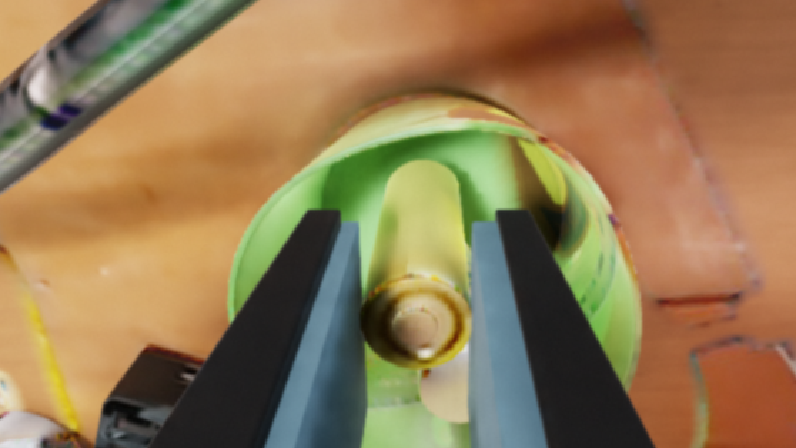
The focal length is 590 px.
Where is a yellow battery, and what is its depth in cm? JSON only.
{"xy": [425, 297], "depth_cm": 7.2}
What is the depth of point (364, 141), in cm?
7.9
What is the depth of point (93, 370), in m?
0.149
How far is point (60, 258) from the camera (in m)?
0.138
